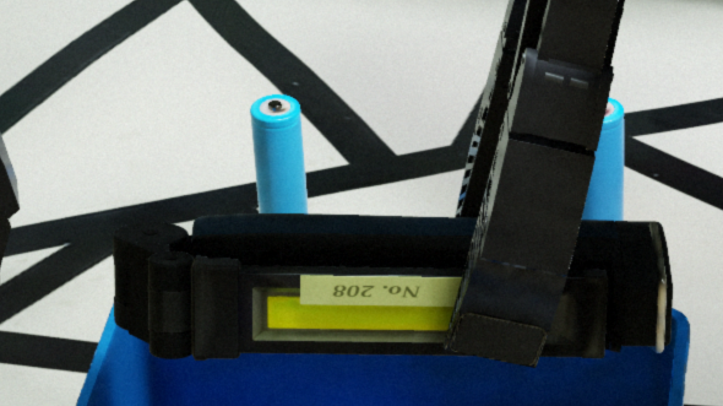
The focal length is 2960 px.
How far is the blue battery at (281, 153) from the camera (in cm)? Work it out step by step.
Actual size ≈ 1.8 cm
Endpoints: (253, 156), (303, 152)
Size in the image = √((303 − 253)² + (156 − 152)²) = 50 px
Depth = focal length × actual size / size in the image = 2960 × 1.8 / 50 = 106.6 cm
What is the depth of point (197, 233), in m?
0.86
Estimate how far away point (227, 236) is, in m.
0.86
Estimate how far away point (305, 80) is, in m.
1.22
